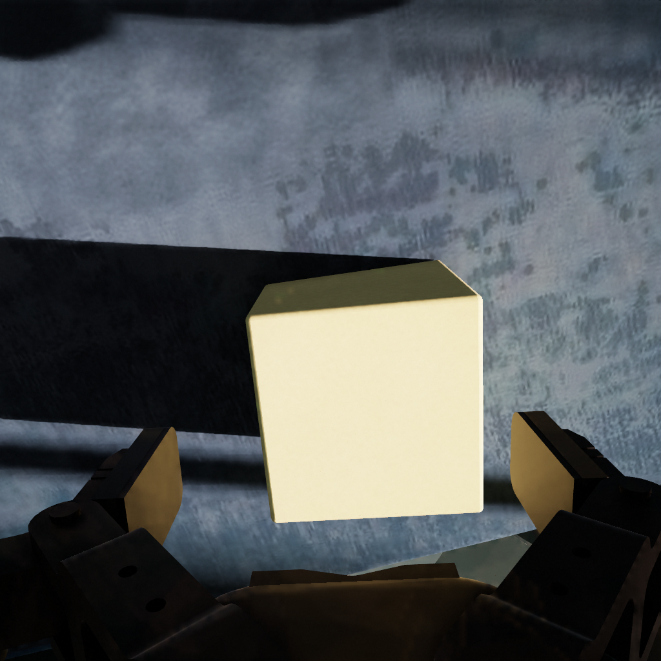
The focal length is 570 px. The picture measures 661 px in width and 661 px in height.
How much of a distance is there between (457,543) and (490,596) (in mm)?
215

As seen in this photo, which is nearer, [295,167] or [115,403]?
[295,167]

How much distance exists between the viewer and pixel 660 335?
9.61 inches

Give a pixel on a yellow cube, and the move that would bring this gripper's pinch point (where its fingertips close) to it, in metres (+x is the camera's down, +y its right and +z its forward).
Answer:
(407, 442), offset (0.005, 0.021, 0.027)

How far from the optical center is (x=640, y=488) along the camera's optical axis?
99 mm

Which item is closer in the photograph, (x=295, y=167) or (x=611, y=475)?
(x=611, y=475)

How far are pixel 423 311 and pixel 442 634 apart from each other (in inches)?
4.26

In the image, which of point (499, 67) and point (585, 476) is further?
point (499, 67)

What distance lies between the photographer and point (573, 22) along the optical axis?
215mm

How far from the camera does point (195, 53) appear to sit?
0.218 m

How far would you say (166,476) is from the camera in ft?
0.446

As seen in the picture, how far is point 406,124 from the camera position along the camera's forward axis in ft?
0.734

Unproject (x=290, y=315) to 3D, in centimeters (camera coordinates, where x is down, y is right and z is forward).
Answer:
(-0.4, -1.2, 17.1)

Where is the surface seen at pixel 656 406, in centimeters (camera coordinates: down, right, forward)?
(3.3, 14.4, 25.2)

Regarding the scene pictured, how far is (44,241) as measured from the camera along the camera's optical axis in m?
0.235

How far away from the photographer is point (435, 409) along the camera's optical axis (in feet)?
0.583

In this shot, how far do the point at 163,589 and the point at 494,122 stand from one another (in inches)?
8.15

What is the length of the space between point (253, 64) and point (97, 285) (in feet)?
0.358
